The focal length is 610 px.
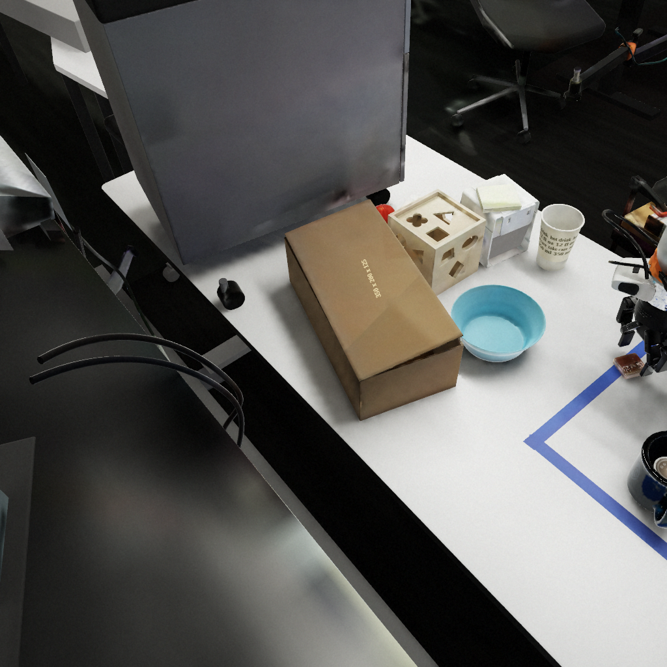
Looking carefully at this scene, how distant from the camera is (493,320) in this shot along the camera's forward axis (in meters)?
1.235

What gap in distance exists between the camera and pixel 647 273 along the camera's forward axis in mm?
959

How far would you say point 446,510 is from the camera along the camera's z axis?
981 mm

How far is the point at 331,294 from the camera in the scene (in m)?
1.129

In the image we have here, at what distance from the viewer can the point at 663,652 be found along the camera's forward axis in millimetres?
831

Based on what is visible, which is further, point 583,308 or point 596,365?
point 583,308

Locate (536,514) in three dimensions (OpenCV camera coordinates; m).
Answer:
(0.324, 0.289, 0.968)

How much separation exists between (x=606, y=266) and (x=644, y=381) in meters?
0.309

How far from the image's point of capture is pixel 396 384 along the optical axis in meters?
1.056

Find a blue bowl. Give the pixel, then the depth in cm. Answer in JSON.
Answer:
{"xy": [501, 318], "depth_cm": 123.6}

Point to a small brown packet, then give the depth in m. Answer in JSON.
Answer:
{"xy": [632, 361], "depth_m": 1.133}

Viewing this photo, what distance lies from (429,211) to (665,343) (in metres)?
0.514

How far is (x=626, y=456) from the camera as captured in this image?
40.36 inches

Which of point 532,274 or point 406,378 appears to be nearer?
point 406,378

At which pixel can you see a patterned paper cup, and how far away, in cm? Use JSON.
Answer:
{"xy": [561, 234], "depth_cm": 123.5}

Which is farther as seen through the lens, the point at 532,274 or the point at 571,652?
the point at 532,274

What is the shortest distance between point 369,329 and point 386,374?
8.9cm

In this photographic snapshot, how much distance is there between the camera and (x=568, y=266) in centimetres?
133.0

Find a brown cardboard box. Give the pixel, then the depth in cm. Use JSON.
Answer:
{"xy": [342, 256], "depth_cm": 118.3}

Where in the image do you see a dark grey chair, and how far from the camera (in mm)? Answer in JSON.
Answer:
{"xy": [529, 38], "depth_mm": 2563}

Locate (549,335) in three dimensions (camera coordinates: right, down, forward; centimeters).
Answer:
(42.9, 0.5, 120.5)

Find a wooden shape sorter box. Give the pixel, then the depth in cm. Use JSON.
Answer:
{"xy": [441, 263], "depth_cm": 123.2}

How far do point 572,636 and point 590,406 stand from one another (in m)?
0.403
